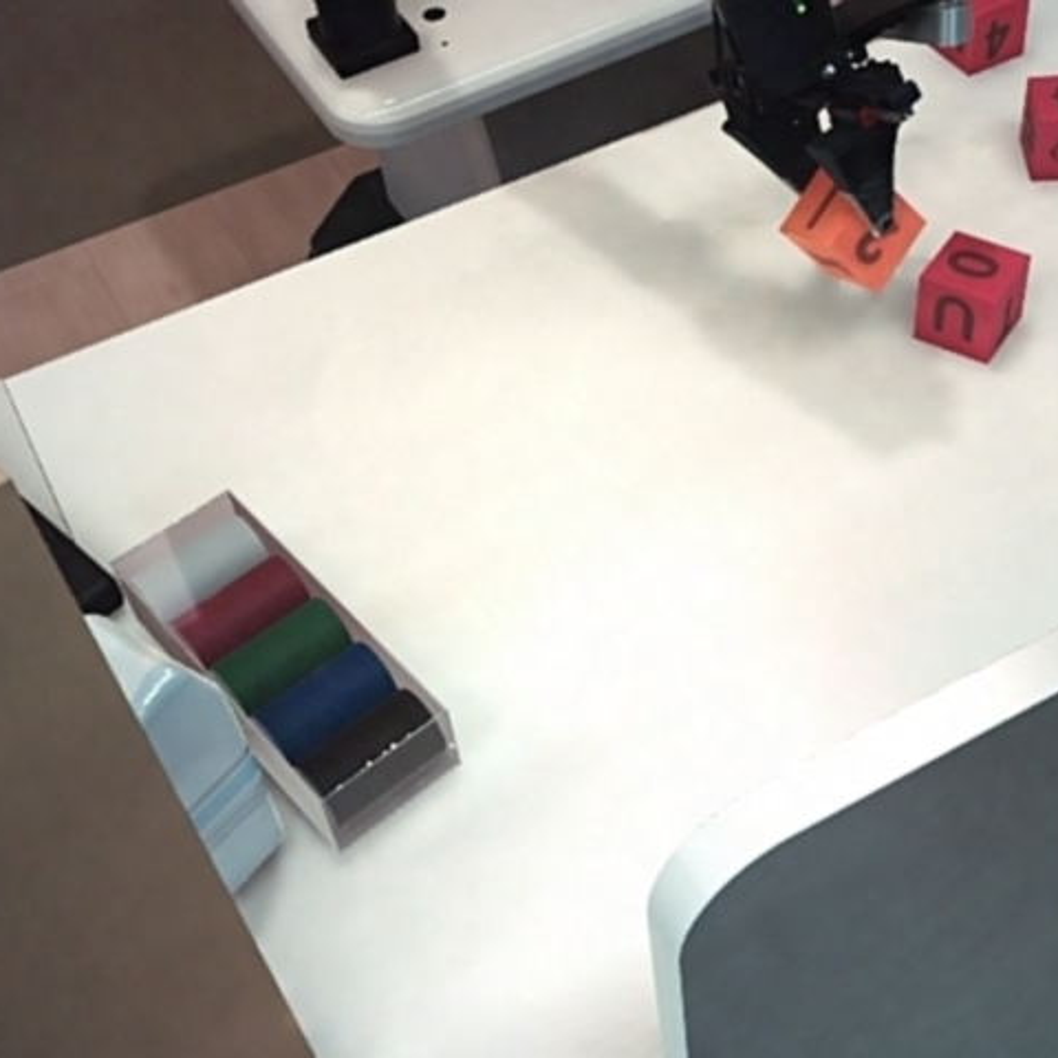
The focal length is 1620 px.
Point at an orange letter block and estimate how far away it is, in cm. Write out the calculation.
Position in the image: (825, 232)
Opposite edges: (802, 193), (902, 259)
Size in pixels = sqrt((902 - 802)**2 + (259 - 193)**2) = 120 px
Real size ~ 7.0 cm
Depth = focal length * real size / size in pixels = 1620 * 7.0 / 120 = 94.5 cm
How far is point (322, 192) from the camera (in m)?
2.378
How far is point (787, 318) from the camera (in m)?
1.023
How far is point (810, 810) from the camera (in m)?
0.400
